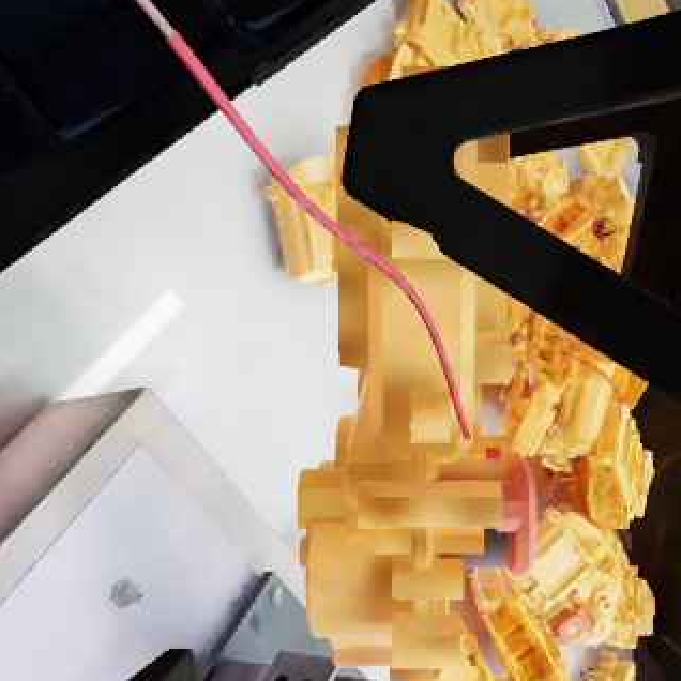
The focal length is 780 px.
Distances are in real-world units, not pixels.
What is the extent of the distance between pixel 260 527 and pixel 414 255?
0.23 meters

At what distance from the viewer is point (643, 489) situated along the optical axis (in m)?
0.57

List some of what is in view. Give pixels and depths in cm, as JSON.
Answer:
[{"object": "orange gearbox", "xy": [399, 579], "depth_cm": 11.3}]

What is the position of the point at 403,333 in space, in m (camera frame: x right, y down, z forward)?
(0.009, -0.001, 0.110)

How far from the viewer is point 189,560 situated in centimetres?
29.6

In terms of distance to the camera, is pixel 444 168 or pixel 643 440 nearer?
pixel 444 168

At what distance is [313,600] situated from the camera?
12.0 centimetres

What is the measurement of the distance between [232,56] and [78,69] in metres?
0.70

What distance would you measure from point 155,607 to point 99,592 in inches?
0.86

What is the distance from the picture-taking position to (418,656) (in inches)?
4.42

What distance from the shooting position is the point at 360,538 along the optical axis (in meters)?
0.11

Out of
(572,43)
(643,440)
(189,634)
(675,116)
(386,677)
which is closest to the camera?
(572,43)

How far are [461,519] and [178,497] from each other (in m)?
0.21

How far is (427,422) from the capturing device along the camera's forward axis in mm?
107

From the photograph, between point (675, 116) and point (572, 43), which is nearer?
point (572, 43)

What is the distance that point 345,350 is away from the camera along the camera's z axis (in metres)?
0.12

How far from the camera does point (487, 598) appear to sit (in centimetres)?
46.6

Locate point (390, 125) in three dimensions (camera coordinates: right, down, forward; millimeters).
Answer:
(7, -29, 103)
